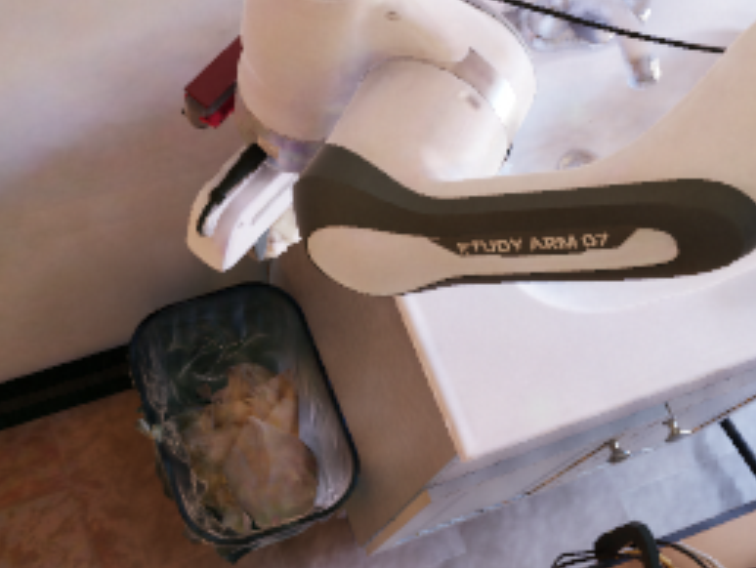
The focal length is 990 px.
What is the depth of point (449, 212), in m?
0.506
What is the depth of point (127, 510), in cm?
167.0
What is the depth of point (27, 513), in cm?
165.0
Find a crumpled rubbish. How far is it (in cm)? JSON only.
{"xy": [271, 469], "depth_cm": 153.8}
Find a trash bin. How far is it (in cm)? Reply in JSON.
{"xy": [218, 323], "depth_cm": 150.4}
